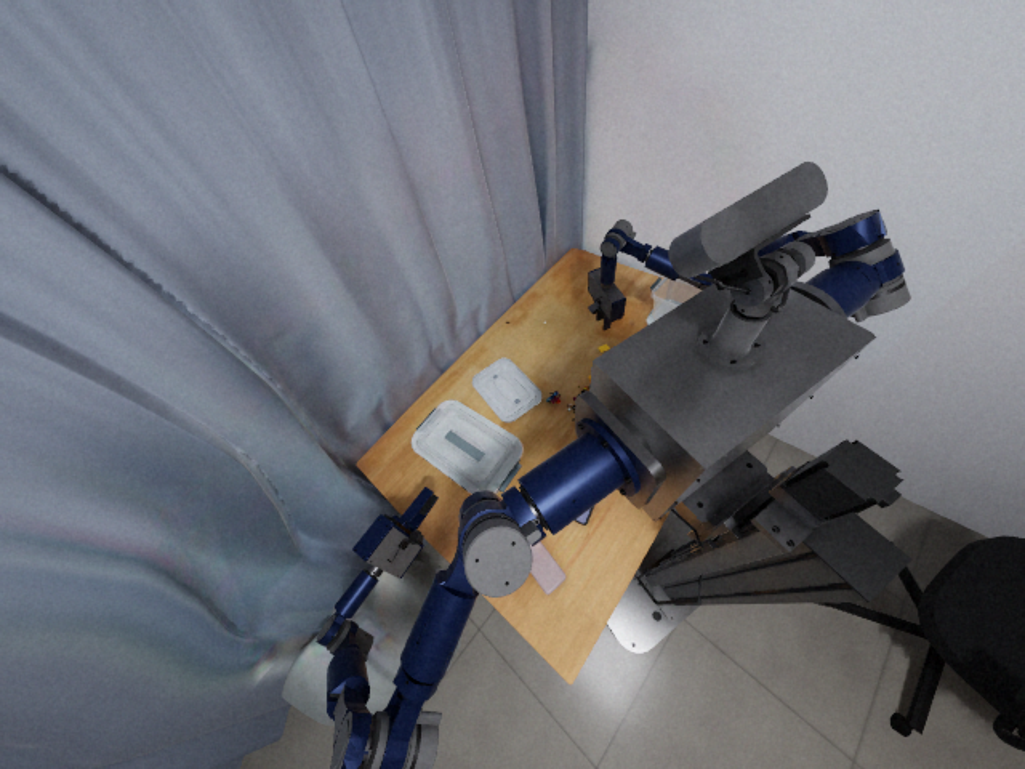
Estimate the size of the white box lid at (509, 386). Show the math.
Real span ≈ 18.0 cm
Edge pixels: (488, 404), (525, 373)
Span in the image = √((525 − 488)² + (404 − 373)²) = 48 px
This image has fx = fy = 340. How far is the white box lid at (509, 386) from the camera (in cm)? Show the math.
Distance from the camera = focal length × real span / span in the image = 340 × 18.0 / 48 = 127.5 cm
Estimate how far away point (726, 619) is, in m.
1.383
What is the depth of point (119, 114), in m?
0.471
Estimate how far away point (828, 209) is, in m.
0.970
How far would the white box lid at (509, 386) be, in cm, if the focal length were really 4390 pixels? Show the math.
Distance from the camera = focal length × real span / span in the image = 4390 × 18.0 / 48 = 1646.2 cm
